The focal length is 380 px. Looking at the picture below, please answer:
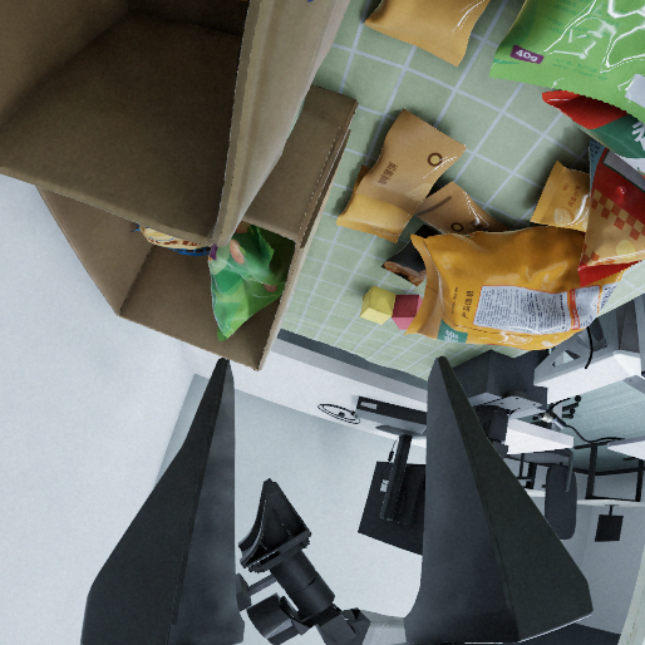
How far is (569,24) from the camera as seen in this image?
0.102 meters

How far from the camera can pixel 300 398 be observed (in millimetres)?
1171

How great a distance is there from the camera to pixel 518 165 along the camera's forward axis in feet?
0.881

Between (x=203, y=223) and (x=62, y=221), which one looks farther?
(x=62, y=221)

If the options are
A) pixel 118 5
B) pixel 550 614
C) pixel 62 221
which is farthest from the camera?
pixel 62 221

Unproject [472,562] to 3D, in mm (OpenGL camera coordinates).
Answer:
(36, -58, -74)

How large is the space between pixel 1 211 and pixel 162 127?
148 millimetres

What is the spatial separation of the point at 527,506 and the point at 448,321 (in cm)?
28.0

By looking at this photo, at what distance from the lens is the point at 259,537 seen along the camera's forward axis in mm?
430

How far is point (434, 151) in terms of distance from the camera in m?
0.266

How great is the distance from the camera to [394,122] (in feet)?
0.862

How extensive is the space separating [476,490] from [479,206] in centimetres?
31.1

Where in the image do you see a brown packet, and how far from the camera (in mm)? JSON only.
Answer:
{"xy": [434, 152], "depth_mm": 266}

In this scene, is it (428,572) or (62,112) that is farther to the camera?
(62,112)

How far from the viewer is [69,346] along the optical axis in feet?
1.227

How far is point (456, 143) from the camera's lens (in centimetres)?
25.3

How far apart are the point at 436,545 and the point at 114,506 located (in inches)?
36.04

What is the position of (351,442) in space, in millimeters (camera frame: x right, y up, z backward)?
(122, -487, -1489)
